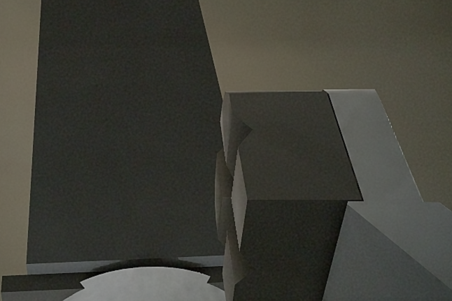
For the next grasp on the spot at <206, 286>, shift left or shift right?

Right

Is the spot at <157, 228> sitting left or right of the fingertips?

Right

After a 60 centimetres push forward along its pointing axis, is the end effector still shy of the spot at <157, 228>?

No

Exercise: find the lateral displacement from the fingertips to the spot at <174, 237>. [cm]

Right by 3.7 centimetres

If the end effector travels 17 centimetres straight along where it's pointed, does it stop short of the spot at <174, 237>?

Yes

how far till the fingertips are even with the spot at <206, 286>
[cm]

23.2 centimetres

